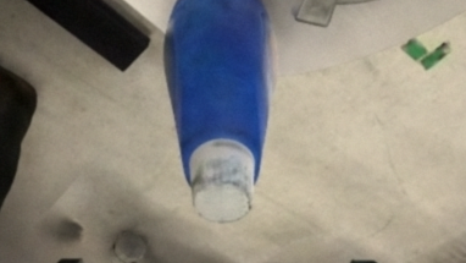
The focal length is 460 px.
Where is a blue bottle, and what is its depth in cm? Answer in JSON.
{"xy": [199, 40], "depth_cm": 18.3}
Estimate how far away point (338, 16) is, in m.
0.244
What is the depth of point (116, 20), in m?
0.689
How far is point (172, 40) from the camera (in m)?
0.196
